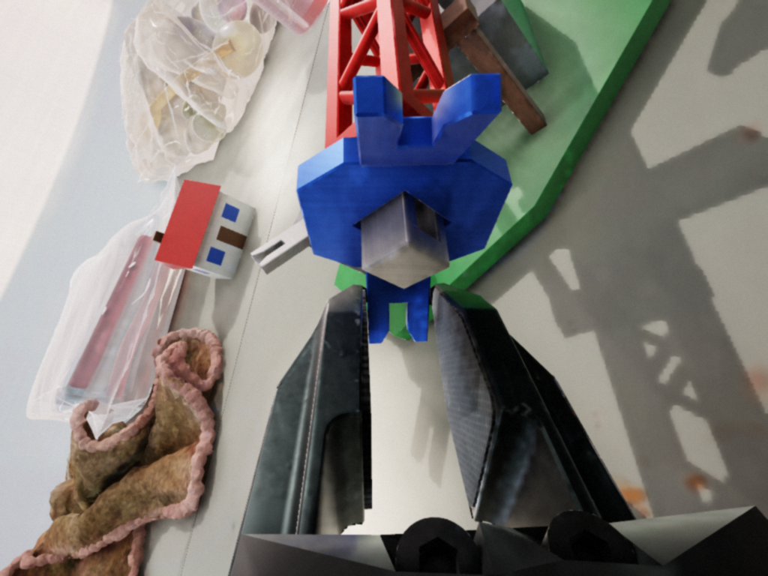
- left or right for the house
A: left
B: right
- A: left
- How far ahead of your fingertips is the brown cloth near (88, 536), counting only the way the gripper faces?
A: 15.5cm
B: 7.1cm
- B: 7.1cm
- What is the forward (approach-axis) distance from the jaw tips to the house?
A: 9.6cm
B: 21.1cm
- B: 21.1cm
- Compute the lateral displacement of the brown cloth from the center of the fingertips.
A: 21.5cm to the left
B: 21.5cm to the right
- A: 21.5cm to the left
